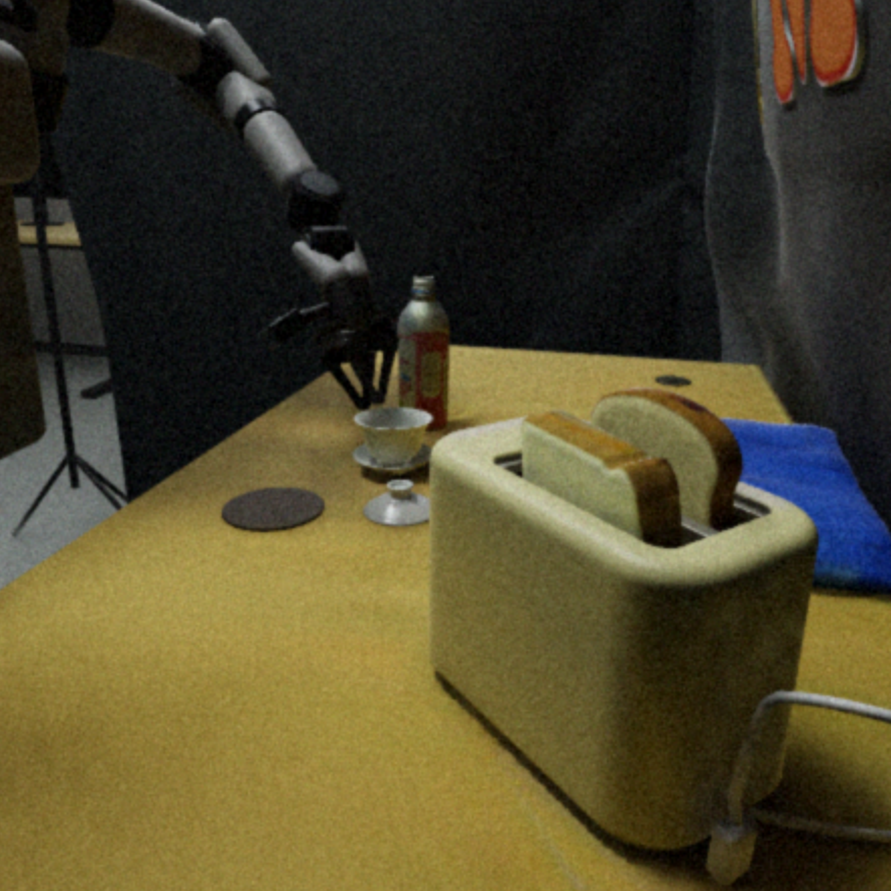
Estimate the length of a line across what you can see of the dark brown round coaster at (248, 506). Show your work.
Real size ≈ 10.1 cm
Opposite edges: (221, 510), (324, 510)
Size in pixels = 324 - 221 = 103 px
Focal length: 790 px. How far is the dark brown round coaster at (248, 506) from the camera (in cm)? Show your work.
Depth = focal length × real size / size in pixels = 790 × 10.1 / 103 = 77.5 cm
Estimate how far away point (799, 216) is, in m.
0.907
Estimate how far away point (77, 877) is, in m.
0.387
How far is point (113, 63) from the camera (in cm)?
176.6
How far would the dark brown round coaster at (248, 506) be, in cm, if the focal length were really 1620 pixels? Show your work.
Depth = focal length × real size / size in pixels = 1620 × 10.1 / 103 = 158.9 cm
